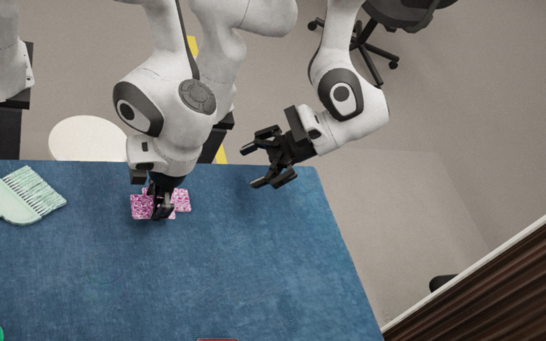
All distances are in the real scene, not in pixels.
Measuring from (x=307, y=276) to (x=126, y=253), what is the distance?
0.417 metres

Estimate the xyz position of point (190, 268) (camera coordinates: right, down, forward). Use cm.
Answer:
(-17.7, 21.0, 109.7)

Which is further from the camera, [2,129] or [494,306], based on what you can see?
[2,129]

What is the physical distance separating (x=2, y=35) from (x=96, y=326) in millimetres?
603

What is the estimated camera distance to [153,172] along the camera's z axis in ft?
3.177

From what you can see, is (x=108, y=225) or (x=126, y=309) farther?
(x=108, y=225)

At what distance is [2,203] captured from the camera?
101.1 centimetres

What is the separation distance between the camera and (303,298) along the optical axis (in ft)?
3.818

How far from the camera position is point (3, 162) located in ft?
3.529

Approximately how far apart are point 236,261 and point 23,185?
47.5 centimetres

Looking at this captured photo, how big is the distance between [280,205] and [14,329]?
25.59 inches

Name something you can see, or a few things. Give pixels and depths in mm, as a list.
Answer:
- light green hand brush (10, 213): 1005 mm

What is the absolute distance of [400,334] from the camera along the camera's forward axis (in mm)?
1289

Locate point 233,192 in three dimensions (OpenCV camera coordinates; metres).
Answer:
(-0.097, 0.055, 1.270)

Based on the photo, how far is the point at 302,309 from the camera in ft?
3.754

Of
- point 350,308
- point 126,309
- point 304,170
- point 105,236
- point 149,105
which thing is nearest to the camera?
point 149,105

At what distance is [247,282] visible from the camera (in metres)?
1.132

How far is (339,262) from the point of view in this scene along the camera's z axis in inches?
49.88
